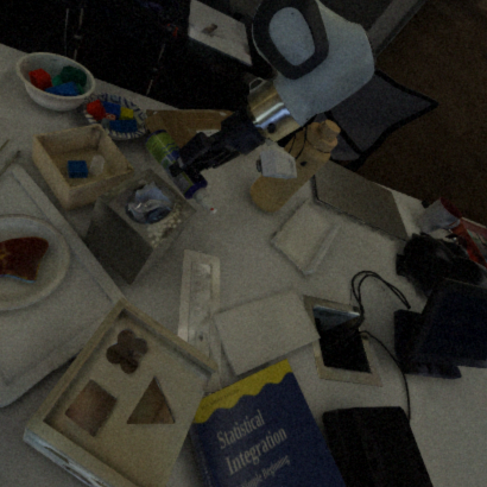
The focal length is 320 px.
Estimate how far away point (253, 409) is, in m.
0.451
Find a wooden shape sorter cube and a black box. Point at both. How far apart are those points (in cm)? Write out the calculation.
Wooden shape sorter cube: at (143, 431), depth: about 30.9 cm
Black box: at (378, 461), depth: about 45.6 cm
Offset in the image plane: about 34.3 cm
Depth offset = 45.6 - 30.9 = 14.7 cm
Distance = sqrt(offset in the image plane^2 + depth offset^2) = sqrt(34.3^2 + 14.7^2) = 37.3 cm
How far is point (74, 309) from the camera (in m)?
0.465
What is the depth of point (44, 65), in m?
0.712
